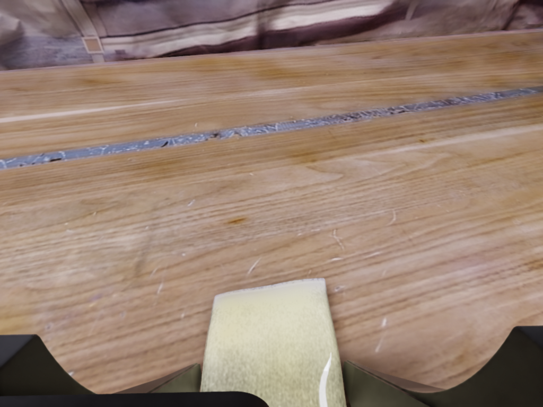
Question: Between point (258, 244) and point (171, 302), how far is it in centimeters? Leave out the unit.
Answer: 7.6

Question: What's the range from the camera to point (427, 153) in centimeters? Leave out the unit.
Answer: 30.8

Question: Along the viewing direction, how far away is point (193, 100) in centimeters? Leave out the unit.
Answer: 38.7

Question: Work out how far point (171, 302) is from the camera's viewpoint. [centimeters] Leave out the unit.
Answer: 19.1

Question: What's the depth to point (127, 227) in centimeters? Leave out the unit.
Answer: 23.5

